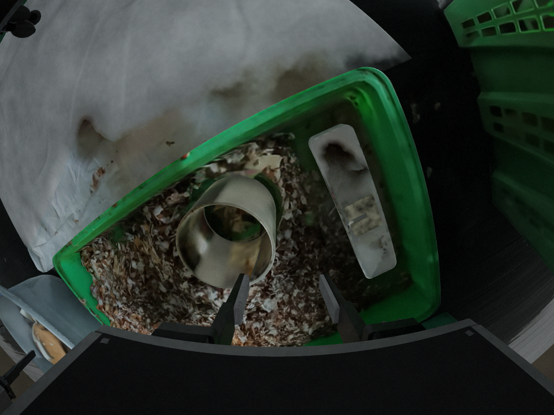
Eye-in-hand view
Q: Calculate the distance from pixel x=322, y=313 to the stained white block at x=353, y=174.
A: 20 cm
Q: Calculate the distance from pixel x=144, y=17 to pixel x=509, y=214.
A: 58 cm
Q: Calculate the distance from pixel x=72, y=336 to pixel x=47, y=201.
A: 24 cm
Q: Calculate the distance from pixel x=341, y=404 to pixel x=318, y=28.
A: 31 cm
